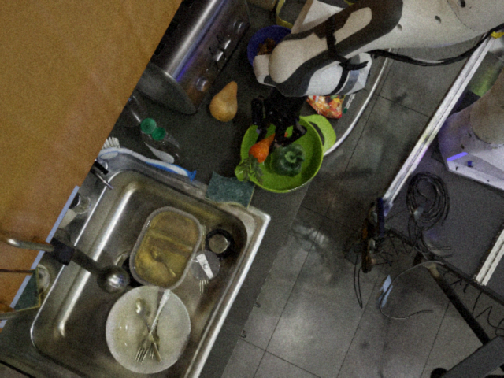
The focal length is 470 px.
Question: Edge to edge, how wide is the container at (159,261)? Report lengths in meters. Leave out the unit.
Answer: 0.153

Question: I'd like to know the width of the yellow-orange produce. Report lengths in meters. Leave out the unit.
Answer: 0.063

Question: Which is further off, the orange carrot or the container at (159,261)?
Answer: container

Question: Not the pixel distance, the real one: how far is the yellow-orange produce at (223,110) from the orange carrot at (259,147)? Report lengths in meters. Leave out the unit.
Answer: 0.173

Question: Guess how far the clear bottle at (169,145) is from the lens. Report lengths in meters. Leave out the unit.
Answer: 1.019

